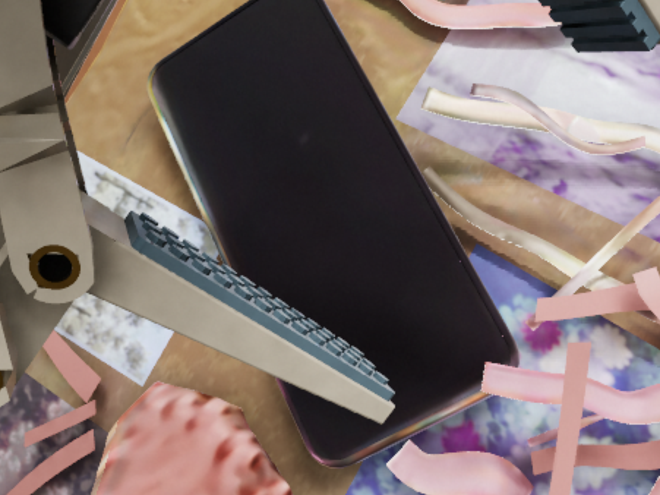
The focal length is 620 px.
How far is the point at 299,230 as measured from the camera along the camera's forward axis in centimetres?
22.8

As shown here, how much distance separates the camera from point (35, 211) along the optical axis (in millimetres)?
78

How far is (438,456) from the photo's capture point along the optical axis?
0.651ft

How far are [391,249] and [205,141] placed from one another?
0.088 m

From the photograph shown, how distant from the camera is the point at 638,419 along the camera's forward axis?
0.533 ft

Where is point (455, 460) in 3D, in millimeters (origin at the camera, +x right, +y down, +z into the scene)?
(42, 71, 195)

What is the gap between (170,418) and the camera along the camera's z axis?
22.7 cm

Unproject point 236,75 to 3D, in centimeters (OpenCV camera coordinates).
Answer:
(-3.6, -6.5, 25.2)

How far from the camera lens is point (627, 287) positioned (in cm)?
19.1

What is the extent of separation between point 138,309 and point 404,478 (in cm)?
13.8

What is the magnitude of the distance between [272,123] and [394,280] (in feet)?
0.256

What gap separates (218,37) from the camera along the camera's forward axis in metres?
0.259

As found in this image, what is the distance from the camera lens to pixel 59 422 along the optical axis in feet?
0.829

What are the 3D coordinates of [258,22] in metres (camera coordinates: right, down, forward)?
(-0.028, -0.086, 0.255)

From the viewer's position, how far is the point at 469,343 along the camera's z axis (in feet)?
0.656
